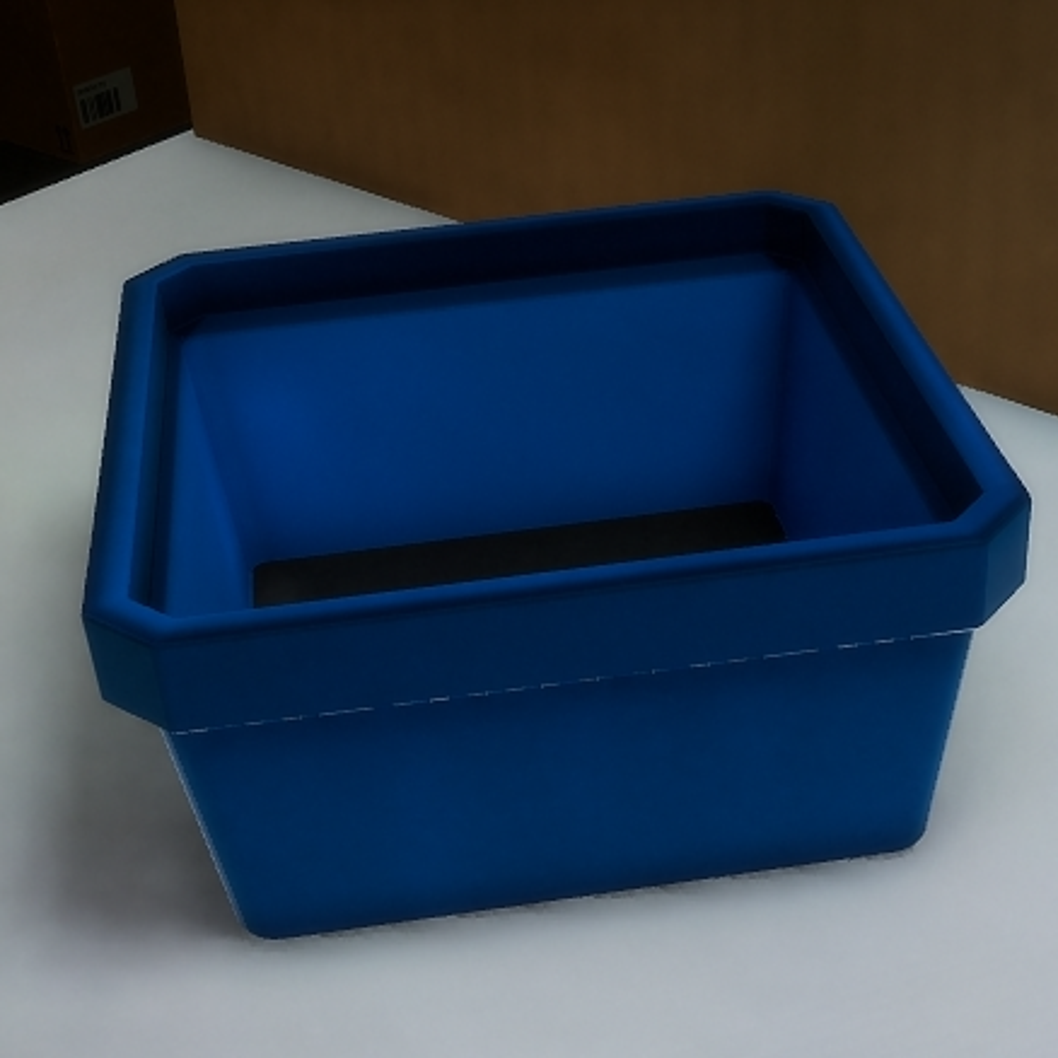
| the blue box at (392, 501) width | 0.11 m |
| depth at the blue box at (392, 501) | 0.33 m |
